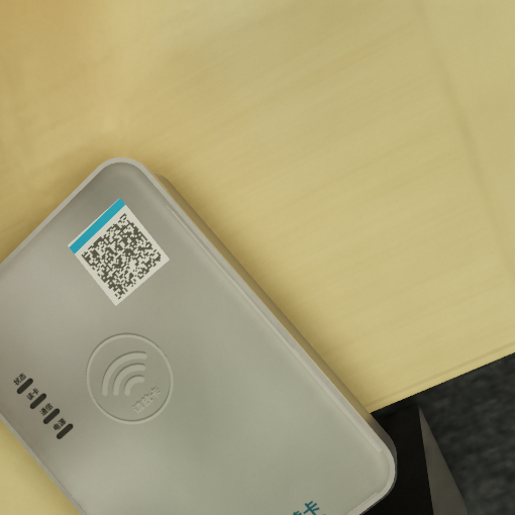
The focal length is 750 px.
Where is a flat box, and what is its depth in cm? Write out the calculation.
Position in the image: (98, 339)
Edges: (58, 488), (274, 303)
Apparent span = sqrt((274 - 58)^2 + (488 - 303)^2) = 284 px
Actual span ≈ 8.7 cm
Distance from the camera = focal length * actual span / apparent span = 750 * 8.7 / 284 = 23.0 cm
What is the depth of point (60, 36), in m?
0.235
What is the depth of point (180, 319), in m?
0.217
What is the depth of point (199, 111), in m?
0.229
